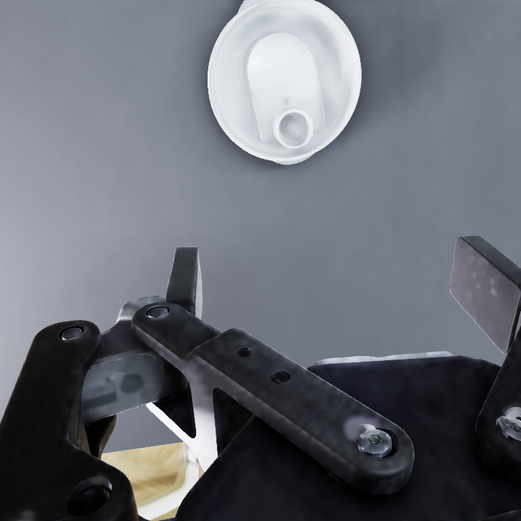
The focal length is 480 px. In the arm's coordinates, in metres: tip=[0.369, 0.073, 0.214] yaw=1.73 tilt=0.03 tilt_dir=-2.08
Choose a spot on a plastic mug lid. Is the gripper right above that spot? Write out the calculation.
Plastic mug lid: pixel (266, 57)
Spot straight below the gripper: (283, 162)
Error right in the image ≈ -0.009 m
Error up in the image ≈ 0.059 m
Image right, in the arm's axes = (cos(yaw), sin(yaw)) = (cos(1.73), sin(1.73)) = (-0.159, 0.987)
Image up, in the arm's axes = (-sin(yaw), cos(yaw)) = (-0.987, -0.159)
Move = error right · image right + error up · image up = -0.009 · (-0.159, 0.987) + 0.059 · (-0.987, -0.159) = (-0.057, -0.018) m
Target = tip + move = (0.369, 0.073) + (-0.057, -0.018) = (0.312, 0.055) m
Distance to move = √((-0.057)² + (-0.018)²) = 0.060 m
Lined up (within 0.02 m)? 0.060 ≥ 0.02, so no
